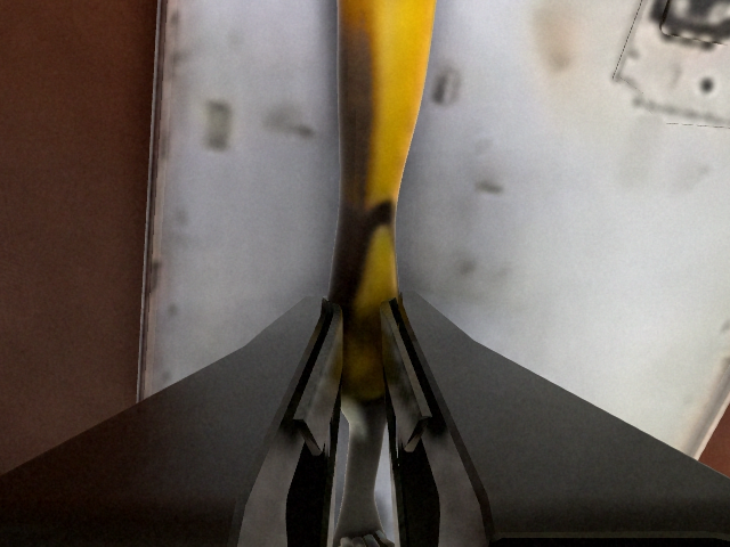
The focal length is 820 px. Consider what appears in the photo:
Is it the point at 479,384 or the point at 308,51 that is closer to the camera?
the point at 479,384

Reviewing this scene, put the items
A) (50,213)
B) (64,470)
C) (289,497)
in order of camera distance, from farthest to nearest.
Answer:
(50,213) → (289,497) → (64,470)

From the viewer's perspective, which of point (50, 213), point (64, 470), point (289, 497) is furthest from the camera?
point (50, 213)

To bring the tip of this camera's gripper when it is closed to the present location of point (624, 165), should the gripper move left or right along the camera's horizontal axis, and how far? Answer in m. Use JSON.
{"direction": "right", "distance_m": 0.041}

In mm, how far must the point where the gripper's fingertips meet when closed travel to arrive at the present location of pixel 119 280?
45

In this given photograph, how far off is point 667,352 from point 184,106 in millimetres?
94

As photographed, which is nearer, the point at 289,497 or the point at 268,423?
the point at 268,423

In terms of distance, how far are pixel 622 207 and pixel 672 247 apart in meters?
0.012

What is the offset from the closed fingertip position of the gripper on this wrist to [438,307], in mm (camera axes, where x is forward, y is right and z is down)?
(8, 13, -5)

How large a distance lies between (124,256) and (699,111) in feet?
0.314

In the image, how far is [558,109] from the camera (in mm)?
123

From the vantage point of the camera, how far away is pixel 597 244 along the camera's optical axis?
5.34 inches

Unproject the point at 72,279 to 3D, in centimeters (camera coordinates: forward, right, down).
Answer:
(14.3, -5.1, 0.1)

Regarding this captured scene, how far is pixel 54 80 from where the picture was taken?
0.407 feet

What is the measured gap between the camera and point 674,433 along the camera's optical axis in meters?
0.157

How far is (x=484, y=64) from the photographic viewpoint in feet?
0.393

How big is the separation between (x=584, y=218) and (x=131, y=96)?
7.4cm

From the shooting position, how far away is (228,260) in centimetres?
13.8

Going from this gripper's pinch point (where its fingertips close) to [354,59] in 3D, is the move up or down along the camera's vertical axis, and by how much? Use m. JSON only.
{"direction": "up", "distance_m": 0.038}

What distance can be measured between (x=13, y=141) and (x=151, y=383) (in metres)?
0.049

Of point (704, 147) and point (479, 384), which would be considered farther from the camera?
point (704, 147)

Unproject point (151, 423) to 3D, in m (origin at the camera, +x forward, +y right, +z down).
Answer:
(0.072, -0.019, 0.013)

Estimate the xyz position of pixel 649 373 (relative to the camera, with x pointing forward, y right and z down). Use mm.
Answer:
(150, 52, 18)

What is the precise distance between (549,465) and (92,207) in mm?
97

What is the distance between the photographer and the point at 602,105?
12.3cm

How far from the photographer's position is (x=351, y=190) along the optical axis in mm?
114

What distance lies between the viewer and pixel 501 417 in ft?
0.239
